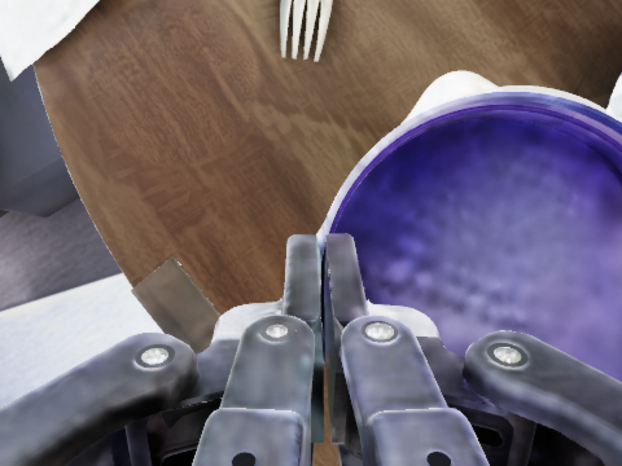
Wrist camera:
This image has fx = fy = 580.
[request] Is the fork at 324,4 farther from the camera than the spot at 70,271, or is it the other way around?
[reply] the spot at 70,271
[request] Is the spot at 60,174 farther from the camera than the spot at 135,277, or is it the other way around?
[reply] the spot at 60,174
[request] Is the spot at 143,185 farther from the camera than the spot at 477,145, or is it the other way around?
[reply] the spot at 143,185
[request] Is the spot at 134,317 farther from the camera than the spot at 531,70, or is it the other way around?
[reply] the spot at 134,317
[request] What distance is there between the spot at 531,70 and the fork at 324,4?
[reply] 12.1 centimetres
